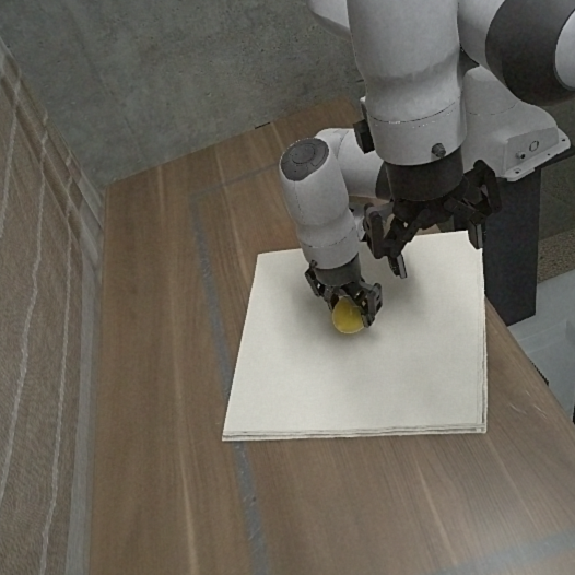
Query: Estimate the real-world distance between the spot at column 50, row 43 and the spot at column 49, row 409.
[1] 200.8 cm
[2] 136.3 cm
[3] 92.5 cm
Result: 3
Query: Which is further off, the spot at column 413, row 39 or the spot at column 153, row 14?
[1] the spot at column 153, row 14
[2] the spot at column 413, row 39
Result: 1
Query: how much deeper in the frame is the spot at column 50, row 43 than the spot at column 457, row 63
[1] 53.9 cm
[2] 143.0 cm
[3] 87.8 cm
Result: 3
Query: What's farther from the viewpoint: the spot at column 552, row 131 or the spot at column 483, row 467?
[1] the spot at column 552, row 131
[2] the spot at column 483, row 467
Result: 1
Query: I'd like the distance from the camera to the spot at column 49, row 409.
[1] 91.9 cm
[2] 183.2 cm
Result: 1
